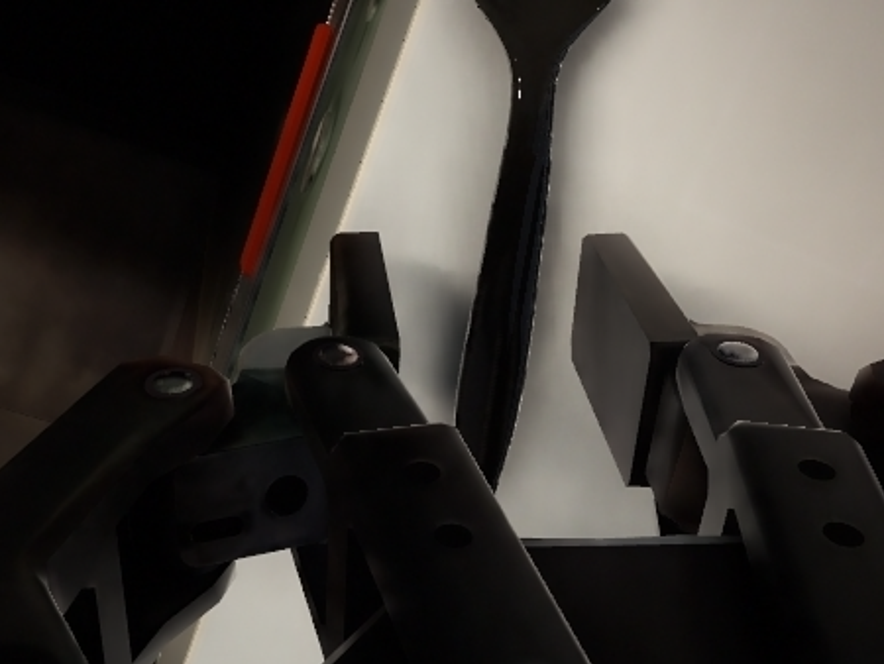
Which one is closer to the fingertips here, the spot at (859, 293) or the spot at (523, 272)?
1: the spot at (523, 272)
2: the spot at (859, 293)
1: the spot at (523, 272)
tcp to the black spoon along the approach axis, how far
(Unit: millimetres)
8 mm
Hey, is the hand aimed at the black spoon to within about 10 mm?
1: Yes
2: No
2: No
